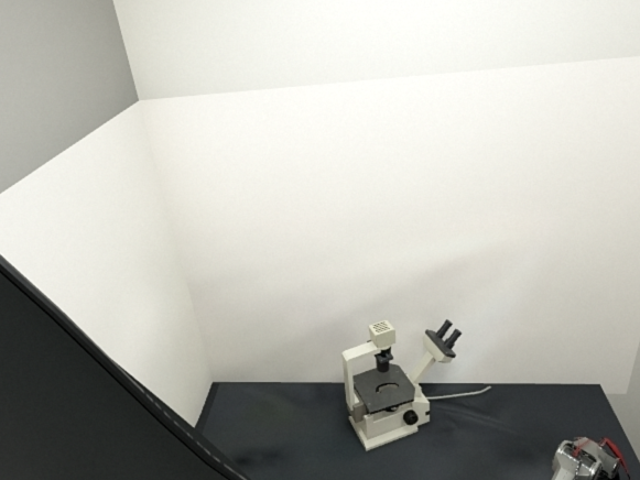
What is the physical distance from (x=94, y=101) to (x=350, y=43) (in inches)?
28.22

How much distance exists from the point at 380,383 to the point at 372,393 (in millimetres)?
52

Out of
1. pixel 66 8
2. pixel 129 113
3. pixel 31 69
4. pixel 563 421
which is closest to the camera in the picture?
pixel 31 69

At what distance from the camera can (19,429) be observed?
1.982 ft

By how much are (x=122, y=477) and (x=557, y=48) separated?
141.2 cm

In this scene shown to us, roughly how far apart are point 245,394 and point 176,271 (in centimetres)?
61.4

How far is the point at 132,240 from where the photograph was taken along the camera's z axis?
58.17 inches

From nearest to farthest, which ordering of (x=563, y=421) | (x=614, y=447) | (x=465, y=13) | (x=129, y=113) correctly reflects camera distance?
1. (x=465, y=13)
2. (x=129, y=113)
3. (x=614, y=447)
4. (x=563, y=421)

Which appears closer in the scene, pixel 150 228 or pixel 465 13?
pixel 465 13

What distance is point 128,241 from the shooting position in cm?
145.2

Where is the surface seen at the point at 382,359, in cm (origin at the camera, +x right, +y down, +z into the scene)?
(20.1, 38.5, 167.9)

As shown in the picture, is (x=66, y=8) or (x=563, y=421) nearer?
(x=66, y=8)

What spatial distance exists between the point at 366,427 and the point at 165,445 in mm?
1265

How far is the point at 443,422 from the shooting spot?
6.164ft

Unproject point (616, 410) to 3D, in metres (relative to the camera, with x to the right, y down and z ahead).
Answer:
(1.128, 0.645, 2.034)

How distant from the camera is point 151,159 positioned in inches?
63.17

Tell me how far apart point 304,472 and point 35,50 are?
1.495 m

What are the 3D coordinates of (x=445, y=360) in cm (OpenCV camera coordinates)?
(42.2, 40.4, 176.1)

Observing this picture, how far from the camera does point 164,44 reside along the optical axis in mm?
1435

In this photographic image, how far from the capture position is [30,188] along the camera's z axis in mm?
1041

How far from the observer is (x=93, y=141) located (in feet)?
4.182

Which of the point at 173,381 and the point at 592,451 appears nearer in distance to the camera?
the point at 592,451

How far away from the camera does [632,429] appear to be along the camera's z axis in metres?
2.080
